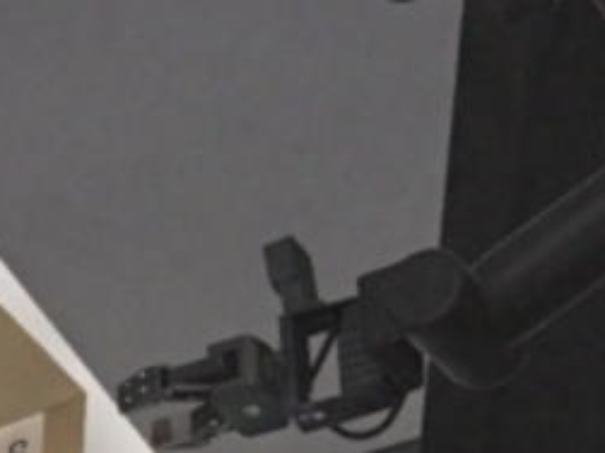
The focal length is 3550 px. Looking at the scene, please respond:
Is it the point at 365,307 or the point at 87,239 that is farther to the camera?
the point at 87,239

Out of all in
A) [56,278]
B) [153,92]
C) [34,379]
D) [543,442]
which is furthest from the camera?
[153,92]

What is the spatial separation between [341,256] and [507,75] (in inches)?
54.31

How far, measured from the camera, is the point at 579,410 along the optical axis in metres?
3.758

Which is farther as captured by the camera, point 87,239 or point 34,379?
point 87,239

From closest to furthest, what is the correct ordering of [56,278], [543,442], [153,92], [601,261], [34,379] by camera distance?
[601,261], [34,379], [543,442], [56,278], [153,92]

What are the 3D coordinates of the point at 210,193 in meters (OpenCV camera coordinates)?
(-0.128, -0.045, 4.941)

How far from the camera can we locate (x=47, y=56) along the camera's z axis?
5186 mm

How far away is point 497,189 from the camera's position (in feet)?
11.694

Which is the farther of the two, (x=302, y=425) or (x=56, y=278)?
(x=56, y=278)

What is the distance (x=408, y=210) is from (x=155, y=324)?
1.457 ft

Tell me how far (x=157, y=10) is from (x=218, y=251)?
1.957 feet

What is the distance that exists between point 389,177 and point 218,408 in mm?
2018

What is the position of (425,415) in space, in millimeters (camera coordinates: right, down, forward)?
(133, 205, 3851)

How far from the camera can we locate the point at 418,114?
16.826 feet

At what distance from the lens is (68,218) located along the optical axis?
15.993 feet

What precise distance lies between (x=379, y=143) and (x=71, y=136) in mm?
440

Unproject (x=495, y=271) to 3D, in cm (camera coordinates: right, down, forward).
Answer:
(15.9, 3.7, 292.1)

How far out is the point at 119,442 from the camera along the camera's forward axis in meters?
3.272

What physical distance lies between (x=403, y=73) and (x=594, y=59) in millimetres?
1753

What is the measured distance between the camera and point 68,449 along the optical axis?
3.180 meters

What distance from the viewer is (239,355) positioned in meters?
2.996

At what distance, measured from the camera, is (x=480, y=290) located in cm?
291.0
